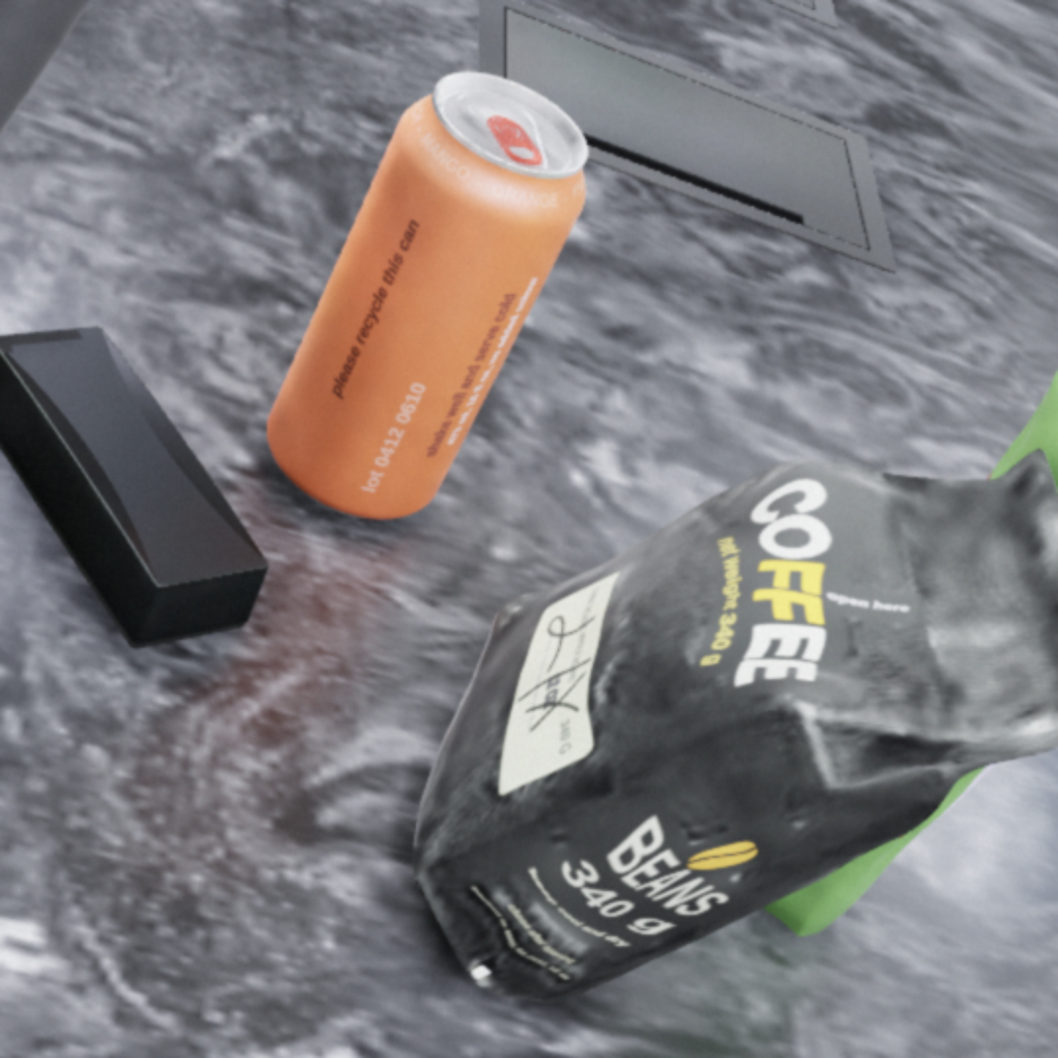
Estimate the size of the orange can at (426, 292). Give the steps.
True size ≈ 16.1 cm
Opposite edges: (321, 504), (529, 88)
Apparent size = √((529 − 321)² + (504 − 88)²) = 465 px
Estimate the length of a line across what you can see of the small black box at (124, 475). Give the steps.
True size ≈ 5.1 cm
Opposite edges: (51, 525), (182, 437)
Apparent size = √((182 − 51)² + (525 − 437)²) = 158 px
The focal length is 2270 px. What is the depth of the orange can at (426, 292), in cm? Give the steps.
Distance = focal length × true size / apparent size = 2270 × 16.1 / 465 = 78.6 cm
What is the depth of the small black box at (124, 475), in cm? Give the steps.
Distance = focal length × true size / apparent size = 2270 × 5.1 / 158 = 73.3 cm
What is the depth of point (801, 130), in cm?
120.4
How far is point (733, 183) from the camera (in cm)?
112.4
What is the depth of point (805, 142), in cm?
119.5
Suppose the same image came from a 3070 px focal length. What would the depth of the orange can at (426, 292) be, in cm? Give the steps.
Distance = focal length × true size / apparent size = 3070 × 16.1 / 465 = 106.3 cm
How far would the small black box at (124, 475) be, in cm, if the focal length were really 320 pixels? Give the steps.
Distance = focal length × true size / apparent size = 320 × 5.1 / 158 = 10.3 cm
